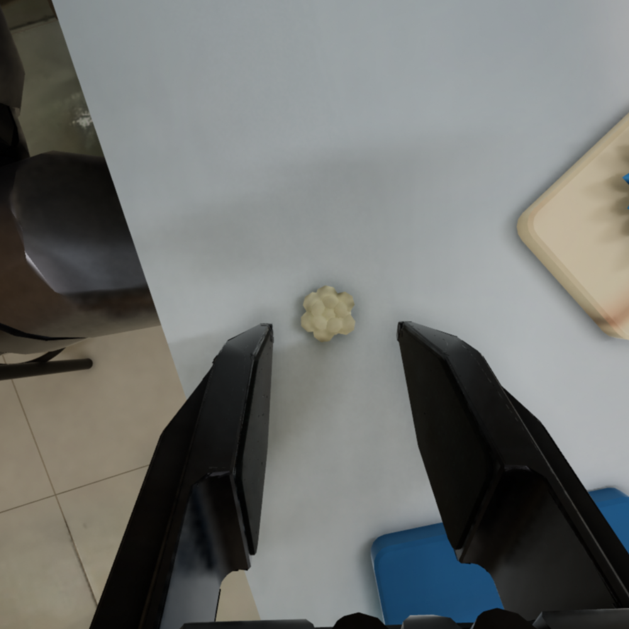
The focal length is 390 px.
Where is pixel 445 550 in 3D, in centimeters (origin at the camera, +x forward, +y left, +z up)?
(12.6, -4.3, -7.7)

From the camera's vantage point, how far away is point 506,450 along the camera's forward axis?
56 millimetres

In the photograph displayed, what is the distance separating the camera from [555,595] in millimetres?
51

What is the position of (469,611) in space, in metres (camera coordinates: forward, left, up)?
(0.127, -0.051, -0.098)

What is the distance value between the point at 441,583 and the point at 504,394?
97 millimetres

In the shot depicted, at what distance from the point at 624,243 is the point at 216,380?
13.1 centimetres

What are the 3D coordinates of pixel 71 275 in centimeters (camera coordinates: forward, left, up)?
(17.0, 10.8, 1.7)

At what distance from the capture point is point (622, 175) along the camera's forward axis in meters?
0.12

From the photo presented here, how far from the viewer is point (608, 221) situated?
0.12 metres

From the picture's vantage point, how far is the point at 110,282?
18.2 cm

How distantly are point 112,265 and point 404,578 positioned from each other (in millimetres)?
177

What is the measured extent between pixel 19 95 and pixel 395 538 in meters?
0.27

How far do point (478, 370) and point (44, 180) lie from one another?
0.19 meters

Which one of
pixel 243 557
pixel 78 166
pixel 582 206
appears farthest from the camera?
pixel 78 166

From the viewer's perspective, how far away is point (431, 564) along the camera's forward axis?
0.413 ft

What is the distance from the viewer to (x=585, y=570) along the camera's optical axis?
0.148 feet

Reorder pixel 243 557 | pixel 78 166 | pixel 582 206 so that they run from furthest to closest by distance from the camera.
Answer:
pixel 78 166, pixel 582 206, pixel 243 557

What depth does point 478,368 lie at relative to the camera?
0.07 m

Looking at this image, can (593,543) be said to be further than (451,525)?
No

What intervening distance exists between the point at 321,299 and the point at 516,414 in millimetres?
70

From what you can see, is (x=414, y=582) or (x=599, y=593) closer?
(x=599, y=593)

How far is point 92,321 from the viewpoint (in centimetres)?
18.5

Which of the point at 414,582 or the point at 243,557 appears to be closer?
the point at 243,557
